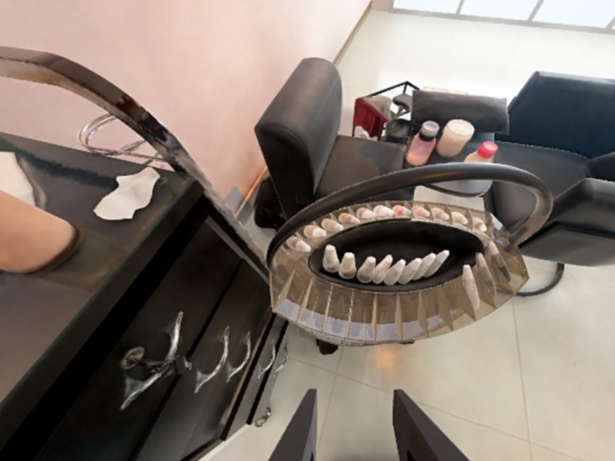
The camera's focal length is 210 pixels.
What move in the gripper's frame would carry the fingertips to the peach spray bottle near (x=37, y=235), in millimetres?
266 left; 44 up; 114 forward
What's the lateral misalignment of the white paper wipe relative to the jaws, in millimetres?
232 left
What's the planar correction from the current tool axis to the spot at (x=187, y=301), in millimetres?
226 left; 75 down
